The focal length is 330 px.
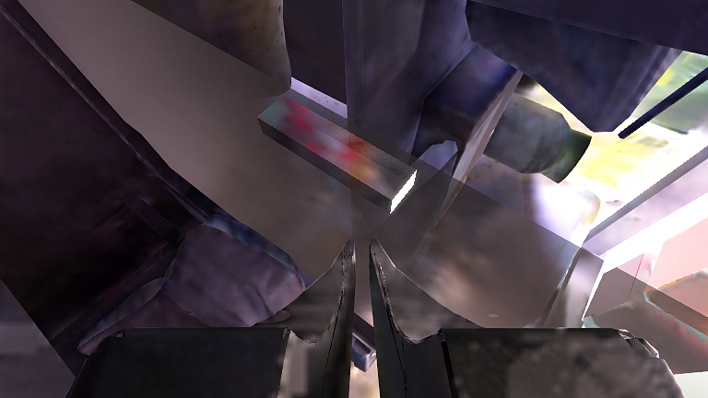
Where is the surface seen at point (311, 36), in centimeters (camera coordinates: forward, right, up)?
(79.0, -10.2, 38.7)

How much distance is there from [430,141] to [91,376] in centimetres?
30.1

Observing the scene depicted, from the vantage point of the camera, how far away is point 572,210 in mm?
476

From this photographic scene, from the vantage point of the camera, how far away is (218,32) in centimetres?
42.7

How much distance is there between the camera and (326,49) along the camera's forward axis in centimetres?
78.9

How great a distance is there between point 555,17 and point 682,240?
49.2 cm

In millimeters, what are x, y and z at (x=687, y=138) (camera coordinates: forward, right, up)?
(466, 467, 85)

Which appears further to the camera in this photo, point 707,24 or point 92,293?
point 92,293

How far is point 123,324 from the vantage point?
664 mm

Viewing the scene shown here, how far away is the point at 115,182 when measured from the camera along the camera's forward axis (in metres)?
0.805

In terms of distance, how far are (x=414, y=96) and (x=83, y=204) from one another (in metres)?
0.849

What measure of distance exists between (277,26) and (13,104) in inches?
19.26

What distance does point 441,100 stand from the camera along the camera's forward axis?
27.5 centimetres

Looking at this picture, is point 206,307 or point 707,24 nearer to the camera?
point 707,24

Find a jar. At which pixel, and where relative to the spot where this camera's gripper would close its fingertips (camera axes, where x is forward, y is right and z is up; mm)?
[524, 129], offset (284, 215, 105)

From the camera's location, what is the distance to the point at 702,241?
0.412 metres

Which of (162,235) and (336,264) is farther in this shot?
(162,235)

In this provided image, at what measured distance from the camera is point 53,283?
812 mm
